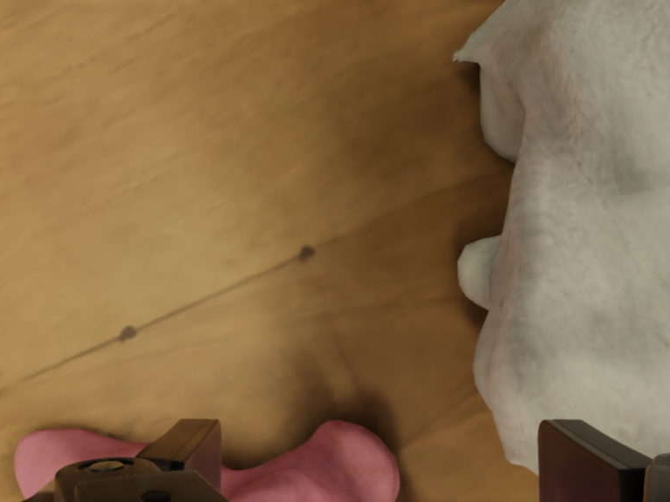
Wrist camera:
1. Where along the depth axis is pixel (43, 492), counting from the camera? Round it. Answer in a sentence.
The z-distance from the camera to pixel (43, 492) is 10 cm.
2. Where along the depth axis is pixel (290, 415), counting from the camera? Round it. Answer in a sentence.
The z-distance from the camera to pixel (290, 415) is 26 cm.
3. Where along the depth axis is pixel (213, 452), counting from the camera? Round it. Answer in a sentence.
The z-distance from the camera to pixel (213, 452) is 12 cm.
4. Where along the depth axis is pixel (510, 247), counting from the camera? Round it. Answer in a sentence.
The z-distance from the camera to pixel (510, 247) is 20 cm.
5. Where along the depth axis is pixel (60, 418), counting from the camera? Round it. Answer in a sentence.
The z-distance from the camera to pixel (60, 418) is 26 cm.
